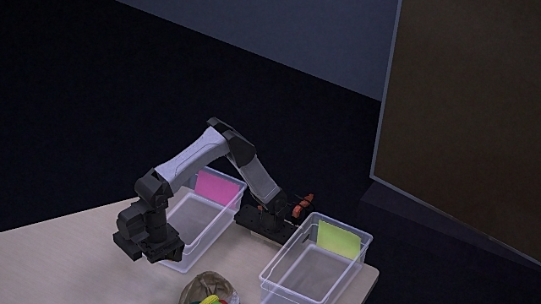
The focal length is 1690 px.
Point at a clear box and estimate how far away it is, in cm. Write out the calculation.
Location: (334, 252)
Endpoints: (284, 244), (343, 291)
Apparent size = √((343 - 284)² + (291 - 244)²) = 75 px
Actual size ≈ 19.5 cm
Depth = focal length × actual size / apparent size = 1690 × 19.5 / 75 = 439.4 cm
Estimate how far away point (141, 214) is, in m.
4.07
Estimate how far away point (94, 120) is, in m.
6.06
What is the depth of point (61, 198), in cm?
569.2
